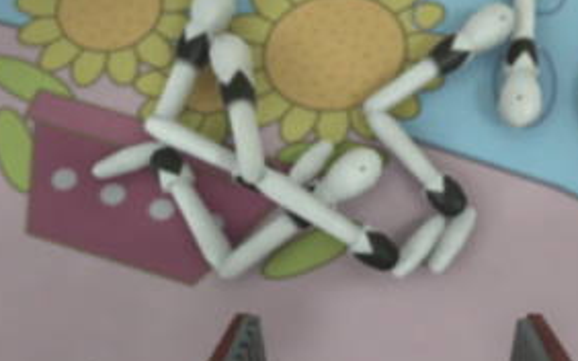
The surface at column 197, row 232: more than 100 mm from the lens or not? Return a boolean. true
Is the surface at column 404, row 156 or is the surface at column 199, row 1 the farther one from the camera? the surface at column 199, row 1
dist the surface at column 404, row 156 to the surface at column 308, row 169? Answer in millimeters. 42 mm
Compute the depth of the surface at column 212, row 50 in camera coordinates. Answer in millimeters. 197 mm
